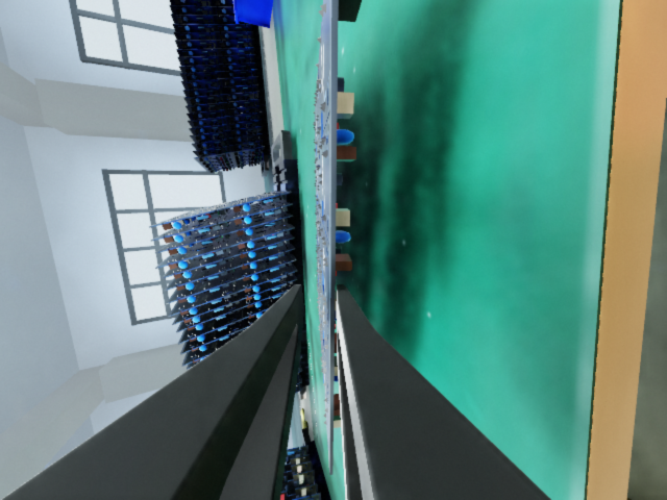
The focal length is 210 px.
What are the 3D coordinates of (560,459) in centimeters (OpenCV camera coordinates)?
(6.4, 5.9, 6.0)

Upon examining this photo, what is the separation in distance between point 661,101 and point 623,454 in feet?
0.33

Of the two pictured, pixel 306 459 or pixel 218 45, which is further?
pixel 218 45

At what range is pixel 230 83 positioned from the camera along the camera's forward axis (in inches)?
20.71

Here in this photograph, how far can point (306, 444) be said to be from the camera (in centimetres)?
43.1

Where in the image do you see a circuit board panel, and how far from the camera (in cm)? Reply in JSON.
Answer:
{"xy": [330, 218], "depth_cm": 6.6}

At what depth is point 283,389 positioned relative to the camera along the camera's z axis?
0.209ft

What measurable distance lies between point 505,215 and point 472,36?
0.06 m

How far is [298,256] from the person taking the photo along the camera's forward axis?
345 millimetres

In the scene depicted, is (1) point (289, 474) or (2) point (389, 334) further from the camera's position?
(1) point (289, 474)

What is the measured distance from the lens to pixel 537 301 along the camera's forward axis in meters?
0.06

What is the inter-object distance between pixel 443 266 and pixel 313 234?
0.659ft

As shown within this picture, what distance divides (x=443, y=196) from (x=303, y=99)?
237 millimetres

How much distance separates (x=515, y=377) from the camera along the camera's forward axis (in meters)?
0.07

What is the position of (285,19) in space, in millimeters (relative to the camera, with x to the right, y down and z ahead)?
(-65, -311, 287)

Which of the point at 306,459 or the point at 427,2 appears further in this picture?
the point at 306,459

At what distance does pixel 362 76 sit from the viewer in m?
0.13

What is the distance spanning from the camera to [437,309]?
9.6cm
